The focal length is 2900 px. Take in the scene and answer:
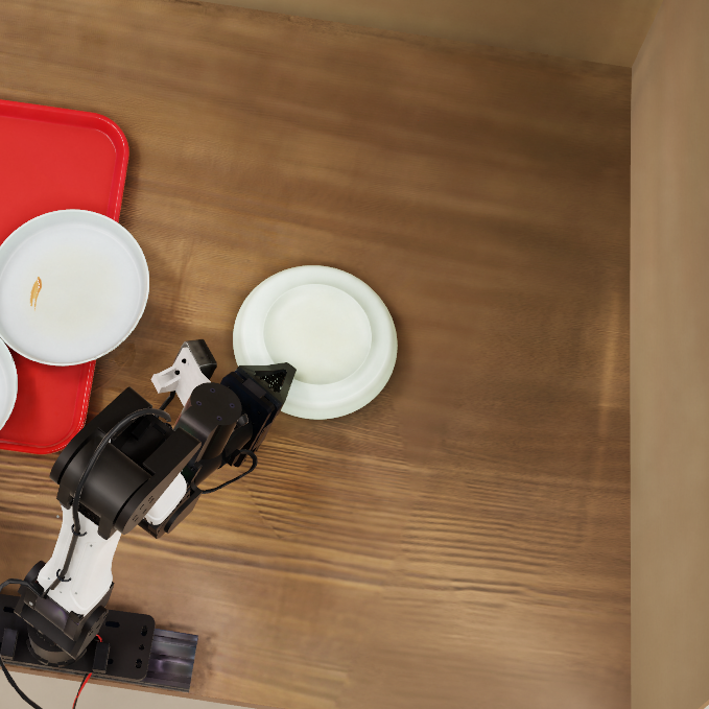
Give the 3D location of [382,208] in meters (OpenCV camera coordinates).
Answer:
(0.032, -0.166, 3.302)

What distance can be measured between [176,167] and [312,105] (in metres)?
0.174

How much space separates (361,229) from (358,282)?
2.99 inches

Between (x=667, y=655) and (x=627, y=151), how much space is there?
661 mm

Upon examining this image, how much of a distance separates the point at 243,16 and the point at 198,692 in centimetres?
79.6

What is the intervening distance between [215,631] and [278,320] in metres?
0.353

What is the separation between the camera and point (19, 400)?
320.3 centimetres

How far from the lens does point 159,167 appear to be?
10.828 ft

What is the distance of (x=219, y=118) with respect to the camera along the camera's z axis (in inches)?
130.84

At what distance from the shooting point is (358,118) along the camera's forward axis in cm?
333.4

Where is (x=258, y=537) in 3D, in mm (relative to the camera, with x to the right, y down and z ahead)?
(-105, 200, 3175)

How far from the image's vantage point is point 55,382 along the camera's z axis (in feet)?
10.538

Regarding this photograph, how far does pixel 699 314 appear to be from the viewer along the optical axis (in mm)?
2901

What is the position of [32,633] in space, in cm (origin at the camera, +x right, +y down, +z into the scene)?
(-33.7, 29.2, 303.8)

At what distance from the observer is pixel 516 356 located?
3257 mm

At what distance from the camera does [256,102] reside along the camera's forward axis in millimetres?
3332

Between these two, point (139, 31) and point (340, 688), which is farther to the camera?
point (139, 31)

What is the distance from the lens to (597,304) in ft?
10.768

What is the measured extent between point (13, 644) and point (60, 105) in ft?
2.099
